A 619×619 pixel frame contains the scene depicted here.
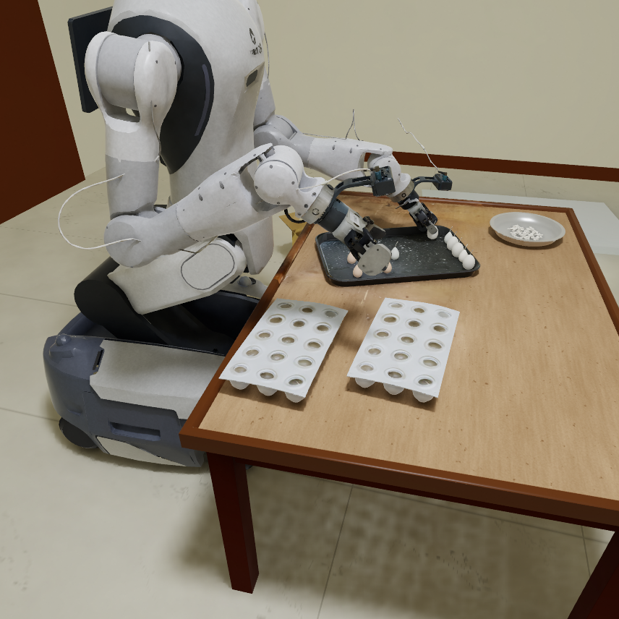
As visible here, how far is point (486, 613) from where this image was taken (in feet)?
3.69

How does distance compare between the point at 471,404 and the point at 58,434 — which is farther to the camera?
the point at 58,434

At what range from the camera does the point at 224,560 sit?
1.24 metres

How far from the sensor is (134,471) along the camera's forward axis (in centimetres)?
147.7

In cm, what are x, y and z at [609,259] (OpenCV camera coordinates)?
(149.7, -25.0, 251.9)

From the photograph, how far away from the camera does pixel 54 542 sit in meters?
1.29

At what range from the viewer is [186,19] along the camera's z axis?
91.8cm

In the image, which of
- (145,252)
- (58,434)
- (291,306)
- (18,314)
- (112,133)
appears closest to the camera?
(112,133)

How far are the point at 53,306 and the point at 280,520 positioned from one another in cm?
146.7

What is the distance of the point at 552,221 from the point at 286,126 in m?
0.84

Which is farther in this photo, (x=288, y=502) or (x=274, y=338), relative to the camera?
(x=288, y=502)

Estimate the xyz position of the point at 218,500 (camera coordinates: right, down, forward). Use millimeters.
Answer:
(-179, 376, 1001)

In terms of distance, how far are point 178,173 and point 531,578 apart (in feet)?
4.08

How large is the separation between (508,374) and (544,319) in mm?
239

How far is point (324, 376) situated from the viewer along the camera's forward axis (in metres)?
1.00

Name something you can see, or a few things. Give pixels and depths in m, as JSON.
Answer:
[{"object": "white mold", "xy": [278, 334], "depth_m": 1.038}, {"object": "shallow round bowl", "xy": [549, 228], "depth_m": 1.531}]

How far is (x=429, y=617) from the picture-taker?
1123 mm

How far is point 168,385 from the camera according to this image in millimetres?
1291
